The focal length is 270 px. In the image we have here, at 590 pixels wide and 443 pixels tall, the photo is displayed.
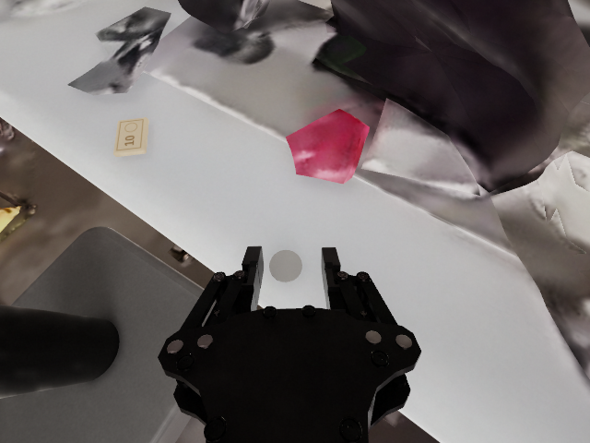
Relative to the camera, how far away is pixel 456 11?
0.15m

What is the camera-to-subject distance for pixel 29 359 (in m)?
0.40

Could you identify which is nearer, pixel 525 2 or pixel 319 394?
pixel 319 394

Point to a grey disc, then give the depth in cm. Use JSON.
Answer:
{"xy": [280, 266], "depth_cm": 19.0}

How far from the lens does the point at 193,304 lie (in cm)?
63.7

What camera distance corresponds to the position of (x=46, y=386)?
45.7 cm

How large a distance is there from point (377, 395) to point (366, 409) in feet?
0.10

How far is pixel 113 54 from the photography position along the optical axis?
0.28m

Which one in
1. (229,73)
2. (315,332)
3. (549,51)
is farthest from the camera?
(229,73)

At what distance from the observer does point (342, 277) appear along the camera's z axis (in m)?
0.13

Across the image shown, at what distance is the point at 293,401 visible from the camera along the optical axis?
0.08 metres

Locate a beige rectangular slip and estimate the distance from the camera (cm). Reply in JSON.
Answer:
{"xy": [127, 134], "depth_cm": 23.3}

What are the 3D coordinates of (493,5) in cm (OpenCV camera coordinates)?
(10.0, -10.9, 13.8)

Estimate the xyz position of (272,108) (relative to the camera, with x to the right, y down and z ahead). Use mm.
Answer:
(-21, -103, 250)

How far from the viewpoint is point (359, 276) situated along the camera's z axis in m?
0.13

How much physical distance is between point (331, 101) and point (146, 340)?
0.63 meters

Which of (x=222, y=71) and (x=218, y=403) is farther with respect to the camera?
(x=222, y=71)

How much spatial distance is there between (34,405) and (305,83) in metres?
0.79

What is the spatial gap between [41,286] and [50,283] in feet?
0.07
